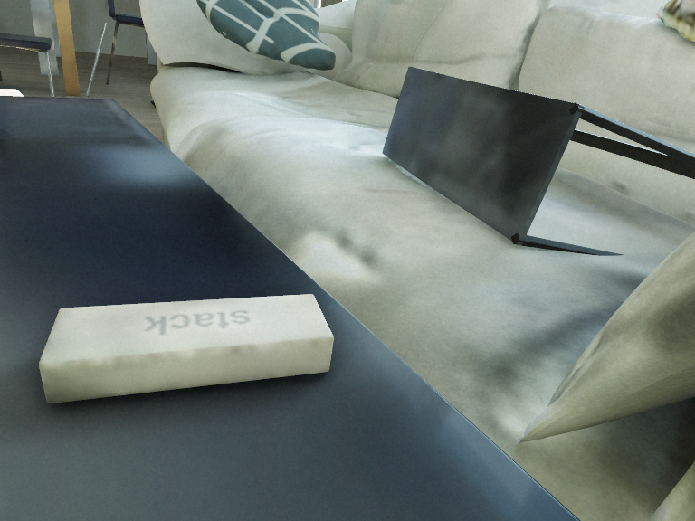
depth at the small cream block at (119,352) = 0.121 meters
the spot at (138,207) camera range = 0.244 meters
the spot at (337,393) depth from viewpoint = 0.138 meters
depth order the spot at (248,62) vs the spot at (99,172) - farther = the spot at (248,62)
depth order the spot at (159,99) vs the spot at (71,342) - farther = the spot at (159,99)
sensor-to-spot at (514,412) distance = 0.220 meters
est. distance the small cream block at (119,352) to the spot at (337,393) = 0.061 meters
